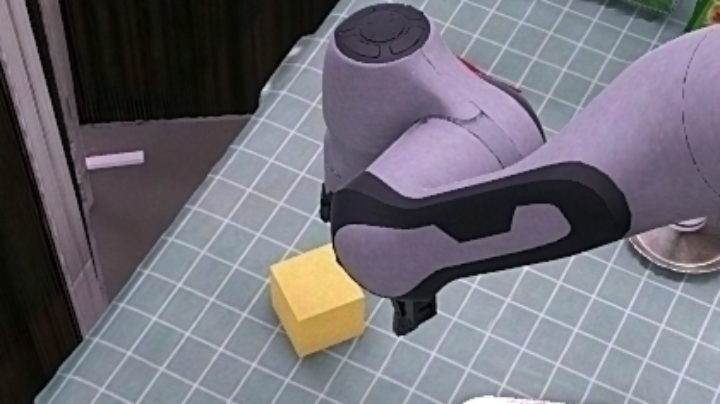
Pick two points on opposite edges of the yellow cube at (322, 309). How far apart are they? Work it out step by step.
Actual size ~ 9.7 cm
Edge pixels: (301, 255), (335, 343)
Size in pixels = sqrt((335 - 301)**2 + (343 - 255)**2) = 94 px
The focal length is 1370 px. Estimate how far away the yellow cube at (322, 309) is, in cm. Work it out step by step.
Distance = focal length * actual size / size in pixels = 1370 * 9.7 / 94 = 141.4 cm
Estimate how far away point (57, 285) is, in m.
1.662
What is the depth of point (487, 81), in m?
1.002
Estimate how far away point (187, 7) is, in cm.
203.2
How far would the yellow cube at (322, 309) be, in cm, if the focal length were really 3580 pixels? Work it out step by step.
Distance = focal length * actual size / size in pixels = 3580 * 9.7 / 94 = 369.4 cm
